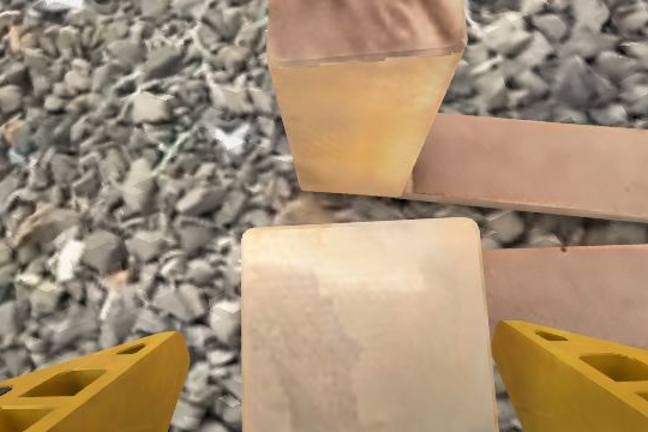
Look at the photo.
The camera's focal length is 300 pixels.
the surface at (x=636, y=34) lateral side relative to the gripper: right
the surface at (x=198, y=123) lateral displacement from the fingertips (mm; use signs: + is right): -93
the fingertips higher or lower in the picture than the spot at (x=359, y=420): higher
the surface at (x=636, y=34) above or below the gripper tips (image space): above
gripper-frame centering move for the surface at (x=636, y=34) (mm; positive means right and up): 183, 97
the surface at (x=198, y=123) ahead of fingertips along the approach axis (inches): 6
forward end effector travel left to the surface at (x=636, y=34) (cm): 14
